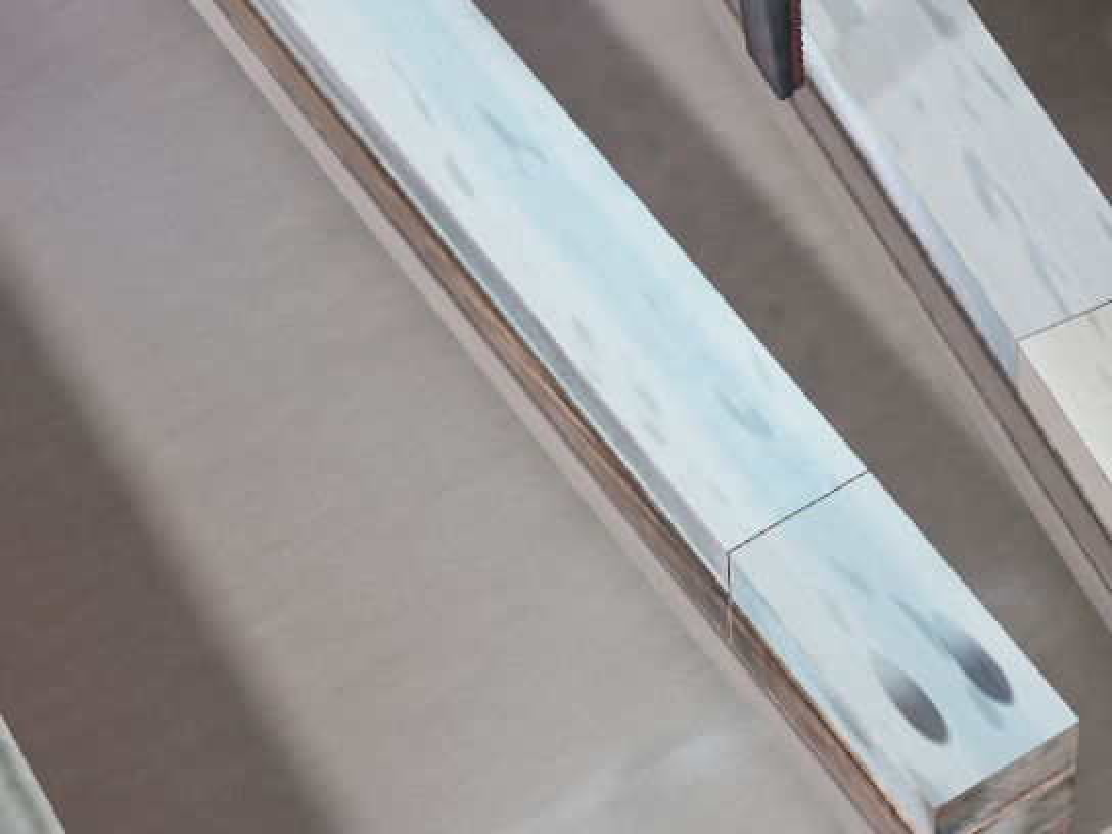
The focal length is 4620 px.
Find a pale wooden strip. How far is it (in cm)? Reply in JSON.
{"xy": [933, 115], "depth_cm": 123.7}
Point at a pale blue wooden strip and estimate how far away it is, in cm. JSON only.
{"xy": [685, 446], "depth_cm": 117.0}
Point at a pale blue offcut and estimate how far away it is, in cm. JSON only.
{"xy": [929, 743], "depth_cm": 111.3}
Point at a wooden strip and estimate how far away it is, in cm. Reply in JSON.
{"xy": [1072, 546], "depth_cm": 120.6}
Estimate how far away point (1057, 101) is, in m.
1.32
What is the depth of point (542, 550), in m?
1.22
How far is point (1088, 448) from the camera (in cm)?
116.7
